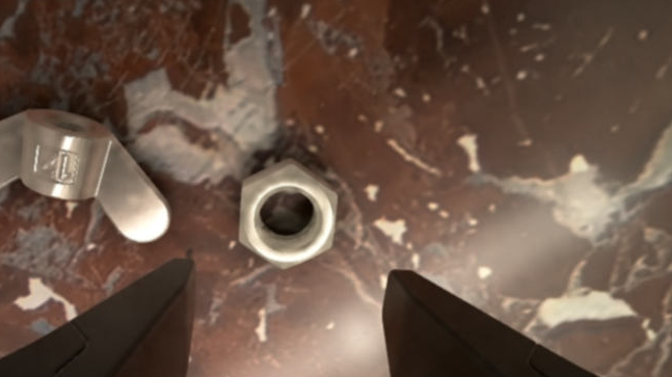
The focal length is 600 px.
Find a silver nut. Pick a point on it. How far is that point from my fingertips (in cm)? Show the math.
Where the fingertips would meet: at (290, 291), depth ≈ 11.4 cm
Silver nut: at (279, 171), depth ≈ 14.3 cm
Forward = object depth - fingertip depth = 14.3 - 11.4 = 2.9 cm
Right of the fingertips ≈ -0.2 cm
Down from the fingertips ≈ -2.7 cm
Total distance = √(forward² + right² + down²) = √(2.9² + (-0.2)² + (-2.7)²) = 4.0 cm
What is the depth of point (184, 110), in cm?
15.0
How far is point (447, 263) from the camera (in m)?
0.165
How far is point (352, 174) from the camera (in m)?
0.156
